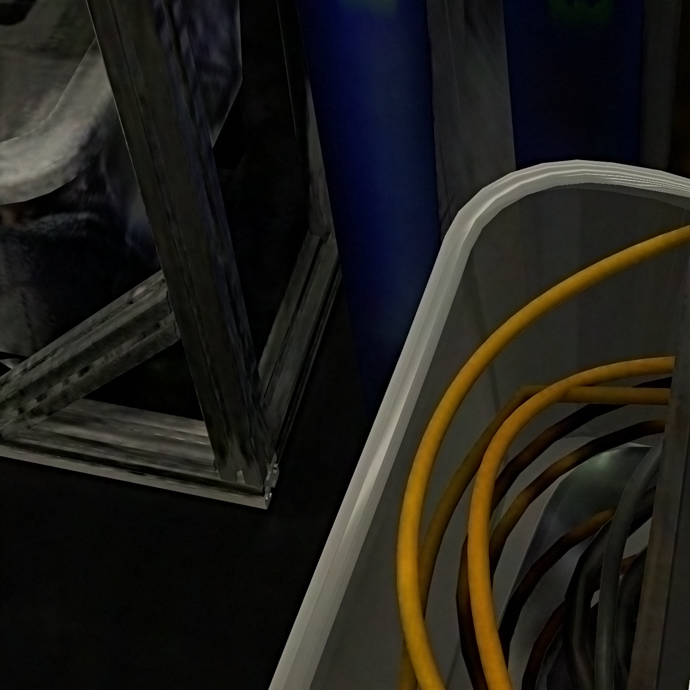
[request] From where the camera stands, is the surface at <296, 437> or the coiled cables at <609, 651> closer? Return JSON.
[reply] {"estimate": "coiled cables at <609, 651>"}
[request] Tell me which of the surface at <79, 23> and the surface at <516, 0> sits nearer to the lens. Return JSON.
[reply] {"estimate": "surface at <516, 0>"}
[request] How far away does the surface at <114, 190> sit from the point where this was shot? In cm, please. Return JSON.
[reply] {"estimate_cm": 97.0}
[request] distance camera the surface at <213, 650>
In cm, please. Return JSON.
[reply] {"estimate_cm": 102.5}
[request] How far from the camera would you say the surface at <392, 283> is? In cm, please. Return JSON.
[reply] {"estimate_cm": 95.6}
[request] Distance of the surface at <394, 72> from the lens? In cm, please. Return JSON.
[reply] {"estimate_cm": 80.1}
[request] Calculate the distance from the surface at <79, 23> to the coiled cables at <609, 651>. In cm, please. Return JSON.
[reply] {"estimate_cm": 73.3}
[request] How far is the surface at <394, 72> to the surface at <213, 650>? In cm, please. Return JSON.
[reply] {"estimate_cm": 49.6}
